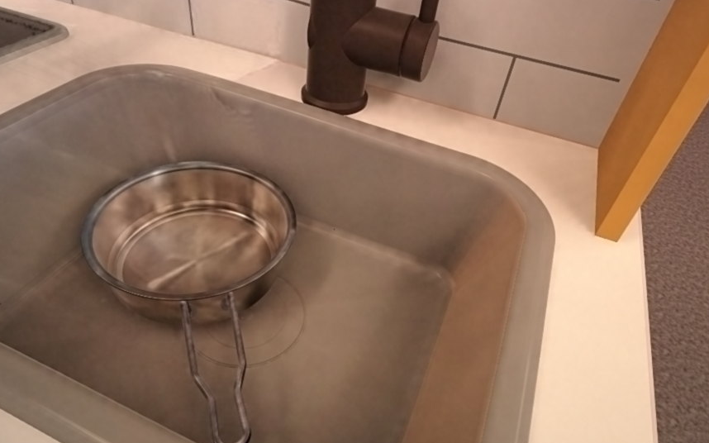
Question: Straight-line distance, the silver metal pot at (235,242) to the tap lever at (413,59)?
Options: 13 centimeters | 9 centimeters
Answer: 13 centimeters

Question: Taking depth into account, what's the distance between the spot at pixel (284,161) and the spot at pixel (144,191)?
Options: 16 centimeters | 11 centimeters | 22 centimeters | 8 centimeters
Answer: 8 centimeters

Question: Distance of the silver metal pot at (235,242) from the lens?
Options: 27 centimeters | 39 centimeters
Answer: 27 centimeters

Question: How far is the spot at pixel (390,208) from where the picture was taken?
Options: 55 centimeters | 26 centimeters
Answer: 26 centimeters

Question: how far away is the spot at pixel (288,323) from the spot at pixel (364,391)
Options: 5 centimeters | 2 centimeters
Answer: 5 centimeters

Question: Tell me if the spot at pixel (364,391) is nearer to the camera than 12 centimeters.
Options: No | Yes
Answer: No

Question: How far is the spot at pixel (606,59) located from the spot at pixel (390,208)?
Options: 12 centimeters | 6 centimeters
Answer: 12 centimeters

